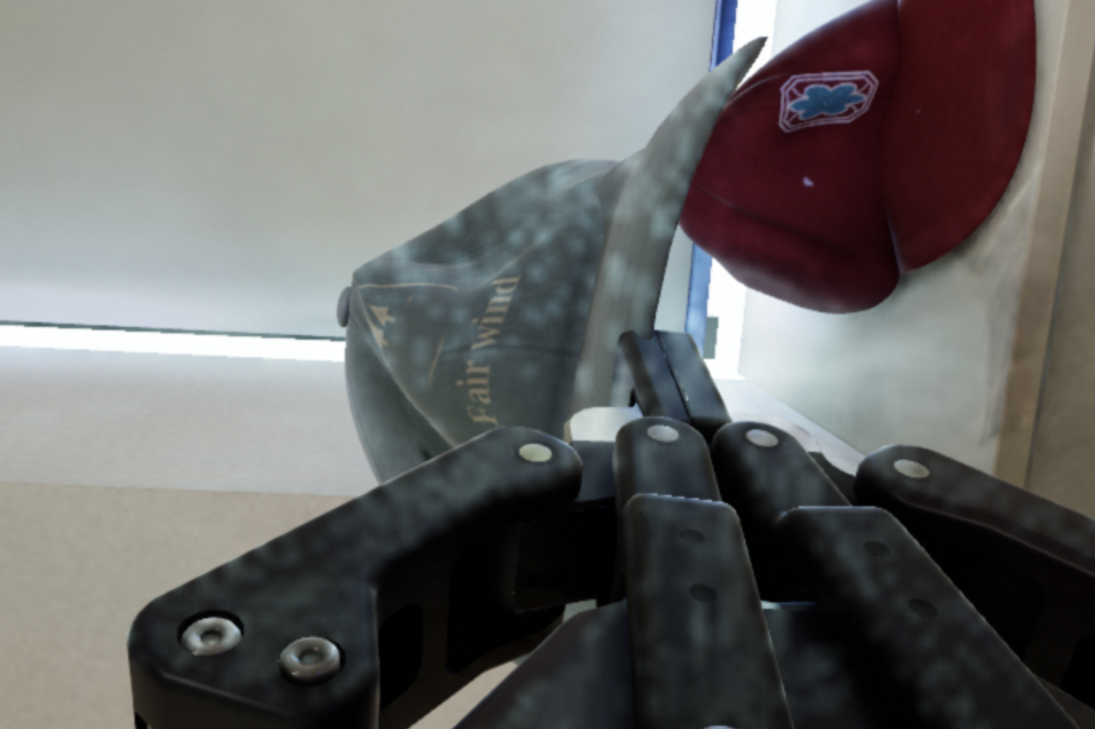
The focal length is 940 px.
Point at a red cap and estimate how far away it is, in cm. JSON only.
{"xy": [858, 165], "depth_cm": 55.6}
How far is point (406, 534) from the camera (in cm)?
10.0
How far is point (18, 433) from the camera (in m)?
0.540
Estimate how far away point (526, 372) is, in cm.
24.5
